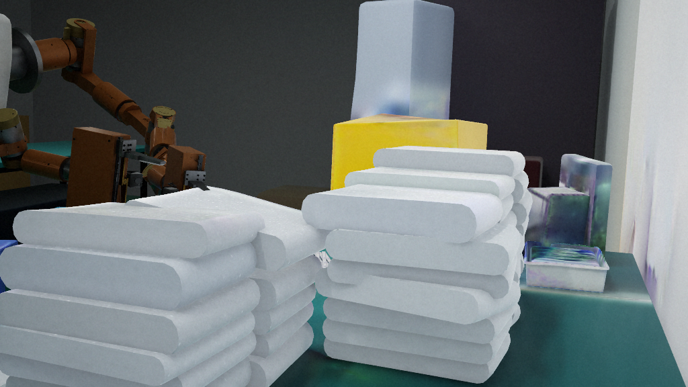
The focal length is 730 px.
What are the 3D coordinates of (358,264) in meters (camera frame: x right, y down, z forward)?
(0.023, 0.111, 1.136)

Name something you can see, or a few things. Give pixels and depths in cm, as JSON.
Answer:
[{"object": "white rounded slab", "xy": [72, 264], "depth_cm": 92.8}]

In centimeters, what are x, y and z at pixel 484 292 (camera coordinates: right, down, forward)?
(20.8, 14.7, 107.8)

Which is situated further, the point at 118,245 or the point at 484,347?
the point at 484,347

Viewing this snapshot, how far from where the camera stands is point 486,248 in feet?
3.480

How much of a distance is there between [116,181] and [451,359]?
2.028 feet

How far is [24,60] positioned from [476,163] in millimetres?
1162

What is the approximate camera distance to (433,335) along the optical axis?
3.696ft

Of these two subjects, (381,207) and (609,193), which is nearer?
(381,207)

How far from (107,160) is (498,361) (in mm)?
719

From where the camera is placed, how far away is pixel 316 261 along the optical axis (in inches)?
48.71

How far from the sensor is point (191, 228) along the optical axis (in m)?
0.906

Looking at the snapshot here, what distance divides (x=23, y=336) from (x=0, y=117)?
1.489ft

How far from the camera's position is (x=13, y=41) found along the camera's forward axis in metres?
1.821

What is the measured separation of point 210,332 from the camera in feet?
3.048

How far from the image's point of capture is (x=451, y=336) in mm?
1116

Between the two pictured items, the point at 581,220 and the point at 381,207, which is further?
the point at 581,220

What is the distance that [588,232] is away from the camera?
1.983 m
